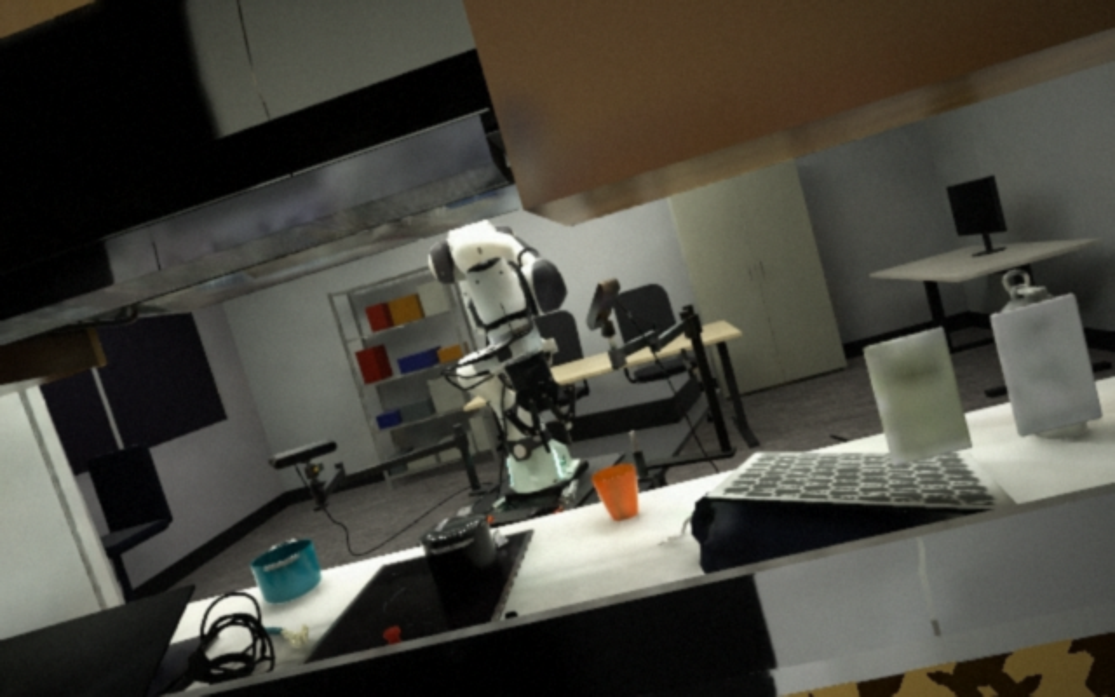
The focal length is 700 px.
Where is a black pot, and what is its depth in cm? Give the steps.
Pixel: (474, 565)
Edge pixels: (430, 569), (494, 542)
Apparent size = √((494 − 430)² + (569 − 542)²) = 69 px
True size ≈ 10.9 cm
Depth = focal length × true size / apparent size = 700 × 10.9 / 69 = 110.6 cm
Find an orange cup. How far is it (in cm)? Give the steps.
Pixel: (624, 497)
Edge pixels: (609, 467), (633, 516)
Apparent size = √((633 − 609)² + (516 − 467)²) = 55 px
True size ≈ 10.0 cm
Depth = focal length × true size / apparent size = 700 × 10.0 / 55 = 127.3 cm
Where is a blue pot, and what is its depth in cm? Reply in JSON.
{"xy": [284, 570], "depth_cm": 126.7}
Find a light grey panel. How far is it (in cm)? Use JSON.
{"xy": [30, 398], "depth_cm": 156.8}
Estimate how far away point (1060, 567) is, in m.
0.64
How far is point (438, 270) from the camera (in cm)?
163.3
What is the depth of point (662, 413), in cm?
233.6
